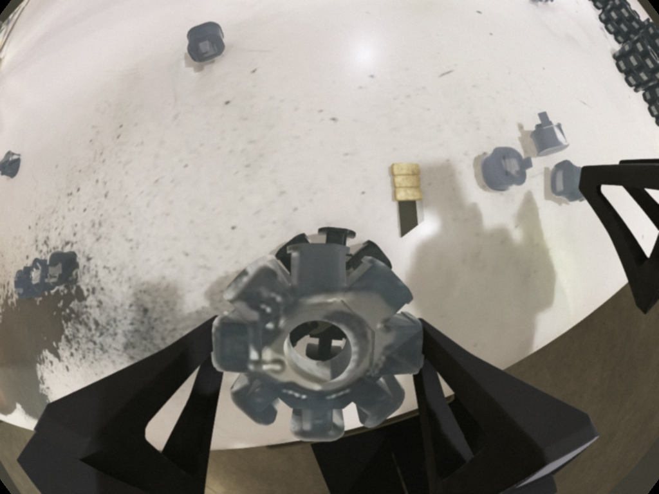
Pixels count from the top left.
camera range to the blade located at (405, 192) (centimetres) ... 17.9
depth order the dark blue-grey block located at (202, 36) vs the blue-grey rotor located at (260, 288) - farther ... dark blue-grey block
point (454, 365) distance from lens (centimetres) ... 6.8
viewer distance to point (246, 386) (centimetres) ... 10.2
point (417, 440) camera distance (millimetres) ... 692
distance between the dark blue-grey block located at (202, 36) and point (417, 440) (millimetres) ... 1011
